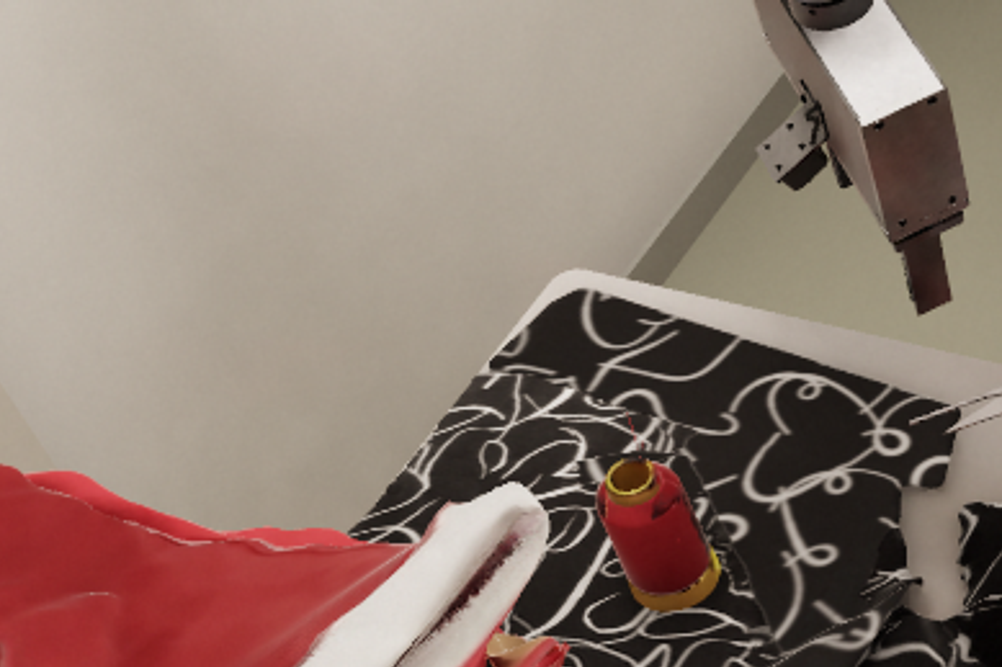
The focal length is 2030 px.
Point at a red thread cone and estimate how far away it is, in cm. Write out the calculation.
Location: (655, 518)
Edge pixels: (616, 552), (695, 514)
Size in pixels = sqrt((695 - 616)^2 + (552 - 514)^2) = 88 px
Real size: about 5.5 cm
Distance from the camera = focal length * real size / size in pixels = 2030 * 5.5 / 88 = 126.9 cm
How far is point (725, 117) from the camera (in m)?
2.80
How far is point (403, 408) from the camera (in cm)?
234.1
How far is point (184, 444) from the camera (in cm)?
204.6
